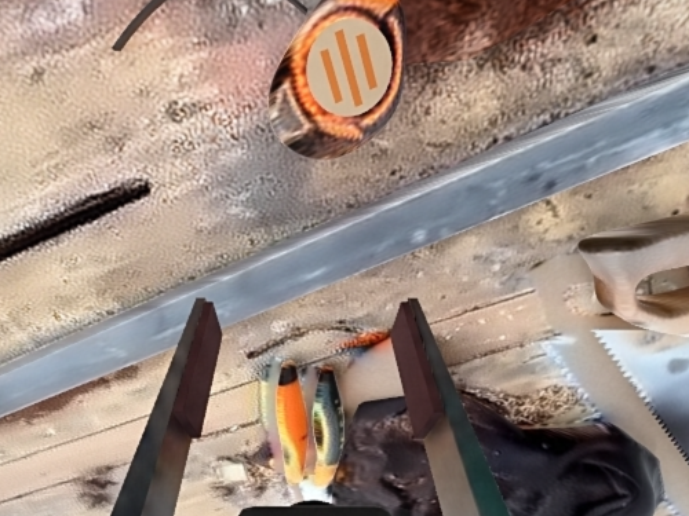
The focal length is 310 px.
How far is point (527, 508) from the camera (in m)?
0.264
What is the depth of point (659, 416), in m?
0.260
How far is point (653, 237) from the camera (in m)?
0.188
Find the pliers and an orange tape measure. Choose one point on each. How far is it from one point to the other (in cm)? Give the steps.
Pliers: pixel (330, 454), depth: about 28.0 cm
Orange tape measure: pixel (365, 55), depth: about 15.2 cm
Gap in the image plane: about 27.3 cm
Depth gap = 28.0 - 15.2 = 12.8 cm
Distance = sqrt(gap in the image plane^2 + depth gap^2) = sqrt(27.3^2 + 12.8^2) = 30.2 cm
